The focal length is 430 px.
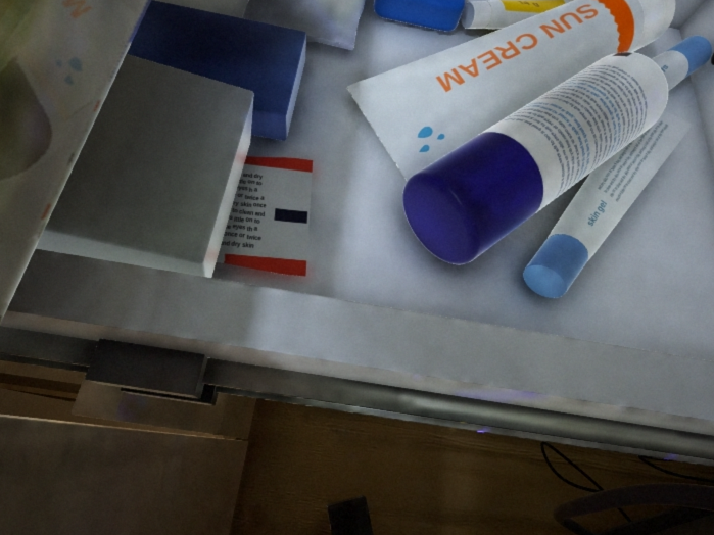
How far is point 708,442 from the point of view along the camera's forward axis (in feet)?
0.436

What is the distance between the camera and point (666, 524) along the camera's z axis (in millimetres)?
771

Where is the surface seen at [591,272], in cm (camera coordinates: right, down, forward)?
(9.8, 0.2, 18.2)

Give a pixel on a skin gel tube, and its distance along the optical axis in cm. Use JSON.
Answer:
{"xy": [615, 178], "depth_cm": 19.1}

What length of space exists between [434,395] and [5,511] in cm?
12.3

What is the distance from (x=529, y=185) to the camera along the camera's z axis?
0.150 meters

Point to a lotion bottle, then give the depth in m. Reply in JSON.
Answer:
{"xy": [597, 128], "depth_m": 0.163}

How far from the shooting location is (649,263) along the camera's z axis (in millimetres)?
188

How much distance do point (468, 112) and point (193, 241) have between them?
129mm

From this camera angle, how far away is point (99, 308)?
0.101 metres

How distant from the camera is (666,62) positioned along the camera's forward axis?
21.4 centimetres

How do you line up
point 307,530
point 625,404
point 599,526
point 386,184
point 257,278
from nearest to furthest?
1. point 625,404
2. point 257,278
3. point 386,184
4. point 307,530
5. point 599,526

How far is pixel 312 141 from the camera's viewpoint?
188mm

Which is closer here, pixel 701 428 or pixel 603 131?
pixel 701 428

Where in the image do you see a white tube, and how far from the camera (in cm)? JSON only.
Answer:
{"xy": [699, 49], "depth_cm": 21.7}

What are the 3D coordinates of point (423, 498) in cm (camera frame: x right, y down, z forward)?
(11.9, 41.8, 78.6)

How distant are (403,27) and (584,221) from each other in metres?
0.133

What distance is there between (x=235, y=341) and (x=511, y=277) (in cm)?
11.8

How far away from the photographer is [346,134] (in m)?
0.192

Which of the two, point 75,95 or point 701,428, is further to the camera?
point 701,428
